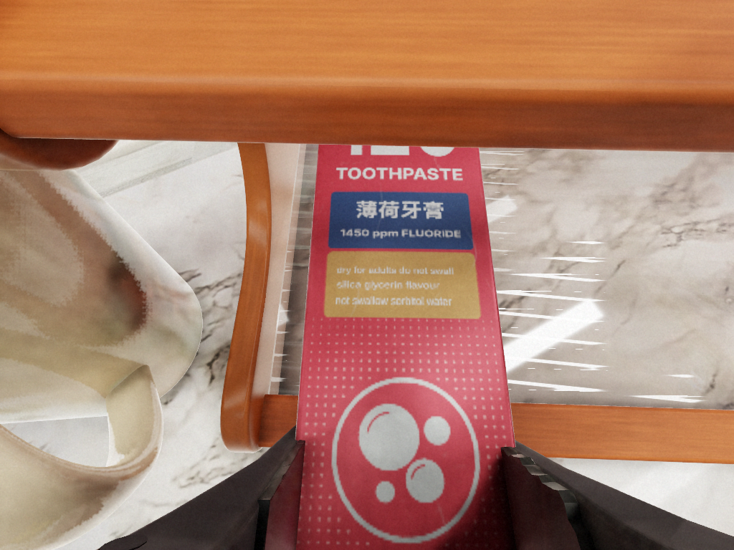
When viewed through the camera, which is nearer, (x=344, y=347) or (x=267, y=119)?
(x=267, y=119)

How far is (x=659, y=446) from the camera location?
0.488ft

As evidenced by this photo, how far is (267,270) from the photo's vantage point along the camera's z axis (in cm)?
15.8

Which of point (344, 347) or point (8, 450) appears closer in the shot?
point (8, 450)

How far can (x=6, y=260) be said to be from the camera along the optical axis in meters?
0.080

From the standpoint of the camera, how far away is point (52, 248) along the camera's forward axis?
0.301ft

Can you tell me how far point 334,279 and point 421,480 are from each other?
0.056 m

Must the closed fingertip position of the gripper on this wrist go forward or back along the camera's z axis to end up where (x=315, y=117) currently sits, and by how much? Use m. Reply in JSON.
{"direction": "back", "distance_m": 0.073}

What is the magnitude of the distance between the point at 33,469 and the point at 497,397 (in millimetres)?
97

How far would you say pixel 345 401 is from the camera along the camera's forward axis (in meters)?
0.097

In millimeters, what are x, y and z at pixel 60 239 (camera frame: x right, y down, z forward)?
(-77, -9, 94)

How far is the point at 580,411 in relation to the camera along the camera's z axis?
6.05 inches

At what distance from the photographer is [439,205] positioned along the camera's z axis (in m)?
0.118

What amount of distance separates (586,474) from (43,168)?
21.1 cm

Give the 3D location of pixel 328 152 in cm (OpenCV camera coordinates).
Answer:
(-1.3, -4.1, 12.6)

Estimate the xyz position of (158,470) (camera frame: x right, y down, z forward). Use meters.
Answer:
(-0.094, 0.088, 0.169)

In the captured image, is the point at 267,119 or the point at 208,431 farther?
the point at 208,431

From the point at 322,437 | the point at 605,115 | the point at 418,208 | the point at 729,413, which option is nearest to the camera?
the point at 605,115

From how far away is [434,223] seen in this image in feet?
0.379

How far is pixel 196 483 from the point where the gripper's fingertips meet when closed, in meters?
0.112

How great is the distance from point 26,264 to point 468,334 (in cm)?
10.8

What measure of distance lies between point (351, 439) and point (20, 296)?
8.4 centimetres

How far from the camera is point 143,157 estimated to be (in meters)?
0.234

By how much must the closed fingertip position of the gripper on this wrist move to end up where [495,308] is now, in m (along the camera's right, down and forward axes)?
(0.027, -0.034, -0.009)

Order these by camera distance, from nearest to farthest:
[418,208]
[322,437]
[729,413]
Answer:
[322,437], [418,208], [729,413]

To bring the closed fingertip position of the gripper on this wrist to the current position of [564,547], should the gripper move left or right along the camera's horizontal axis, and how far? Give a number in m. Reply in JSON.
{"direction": "right", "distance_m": 0.025}

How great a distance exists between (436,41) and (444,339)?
77mm
